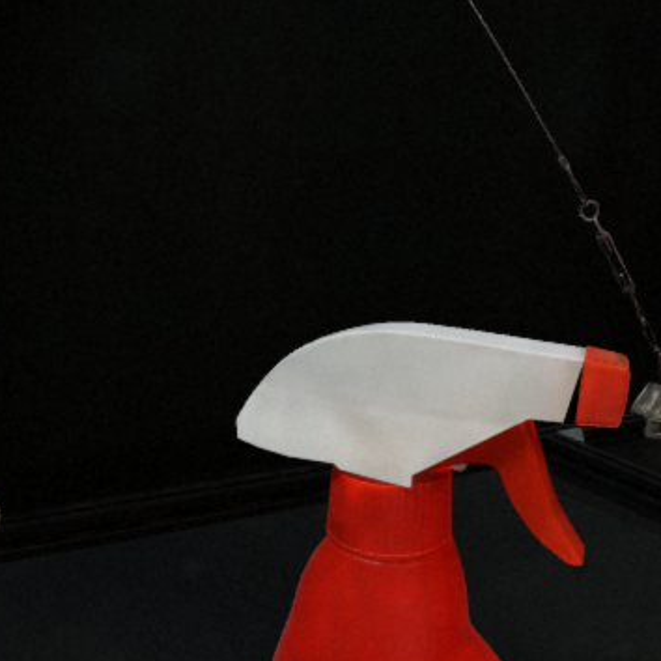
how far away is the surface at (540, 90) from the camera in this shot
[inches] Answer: Approx. 17.2 inches.
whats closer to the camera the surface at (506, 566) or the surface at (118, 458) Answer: The surface at (506, 566).
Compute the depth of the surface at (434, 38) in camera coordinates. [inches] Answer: Approx. 15.4 inches.
